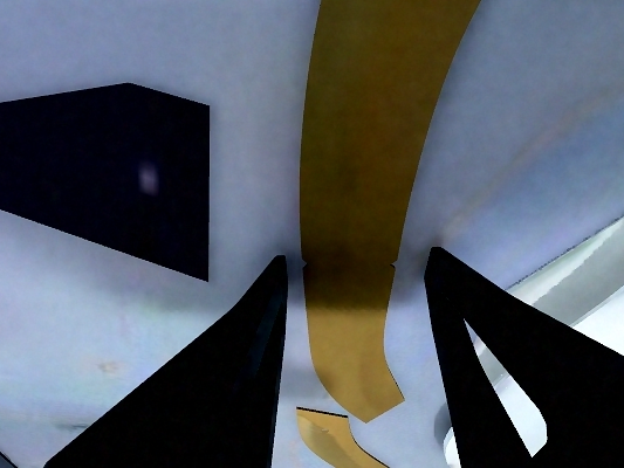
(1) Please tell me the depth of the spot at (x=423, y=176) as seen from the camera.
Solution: 0.093 meters.
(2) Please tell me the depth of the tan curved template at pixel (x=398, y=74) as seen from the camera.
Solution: 0.075 meters.
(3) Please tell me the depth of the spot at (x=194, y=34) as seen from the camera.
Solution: 0.074 meters.
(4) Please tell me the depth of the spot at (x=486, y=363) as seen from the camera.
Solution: 0.149 meters.
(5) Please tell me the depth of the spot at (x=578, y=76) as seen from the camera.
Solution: 0.077 meters.
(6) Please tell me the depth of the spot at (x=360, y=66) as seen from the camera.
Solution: 0.075 meters.
